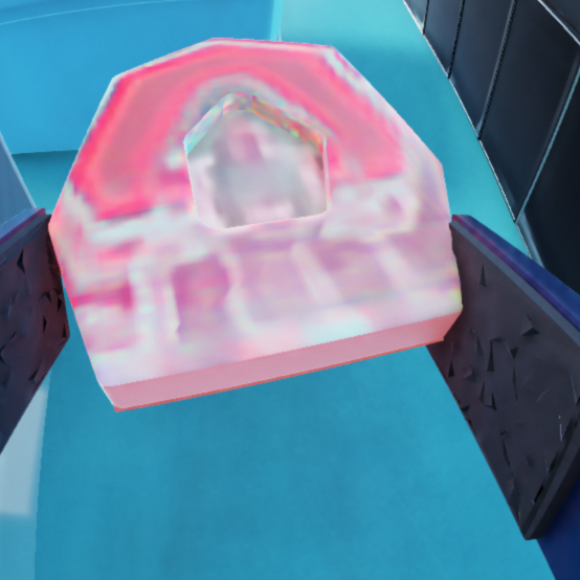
- Tell me the distance from the viewpoint to the surface at (227, 48). Use meters.
- 0.111 metres
- What's the camera's distance to the surface at (400, 230)? Use meters.
- 0.084 metres
- Could you estimate how much farther the surface at (276, 132) is from the camera than the surface at (338, 276)? Use meters.
- 0.025 metres
